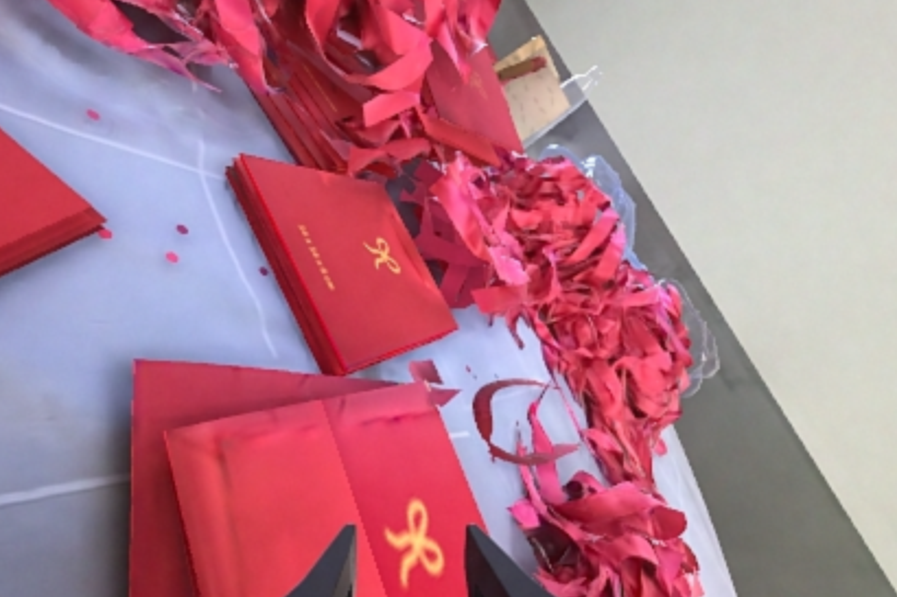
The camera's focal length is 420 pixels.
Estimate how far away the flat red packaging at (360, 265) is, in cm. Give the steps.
Physical size ≈ 14.0 cm
Endpoints: (313, 168), (402, 350)
Apparent size = √((402 - 313)² + (350 - 168)²) = 203 px
Distance from the camera = focal length × physical size / apparent size = 420 × 14.0 / 203 = 29.0 cm
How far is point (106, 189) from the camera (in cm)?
19.2
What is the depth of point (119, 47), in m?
0.20
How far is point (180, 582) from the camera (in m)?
0.13
